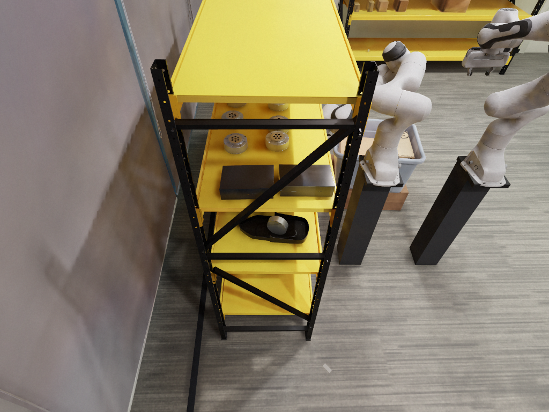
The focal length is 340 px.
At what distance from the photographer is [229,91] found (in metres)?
0.823

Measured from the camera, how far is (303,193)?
1150 millimetres

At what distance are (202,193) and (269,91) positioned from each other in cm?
47.7

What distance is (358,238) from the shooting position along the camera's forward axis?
1.986m

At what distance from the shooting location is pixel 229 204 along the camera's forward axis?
1.133 m

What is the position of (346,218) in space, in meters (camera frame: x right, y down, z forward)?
(0.432, 0.072, 2.011)

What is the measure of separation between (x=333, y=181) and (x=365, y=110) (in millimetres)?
371

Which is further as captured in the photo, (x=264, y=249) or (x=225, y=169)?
(x=264, y=249)

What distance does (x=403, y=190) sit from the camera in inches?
94.65

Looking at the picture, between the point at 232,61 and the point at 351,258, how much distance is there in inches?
60.88

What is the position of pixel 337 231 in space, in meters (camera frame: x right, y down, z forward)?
(0.215, 0.087, 1.144)

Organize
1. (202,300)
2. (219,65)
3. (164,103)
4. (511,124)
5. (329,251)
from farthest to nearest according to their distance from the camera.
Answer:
(202,300), (511,124), (329,251), (219,65), (164,103)

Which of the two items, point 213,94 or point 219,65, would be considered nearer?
point 213,94

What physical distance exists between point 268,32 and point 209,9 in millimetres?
282

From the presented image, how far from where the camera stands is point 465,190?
1.687m

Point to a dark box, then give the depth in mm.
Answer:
(258, 176), 1149 mm

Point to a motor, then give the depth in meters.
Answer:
(280, 224), 1.495 meters

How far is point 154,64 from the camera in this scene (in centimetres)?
74.3

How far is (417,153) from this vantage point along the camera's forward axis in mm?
2196
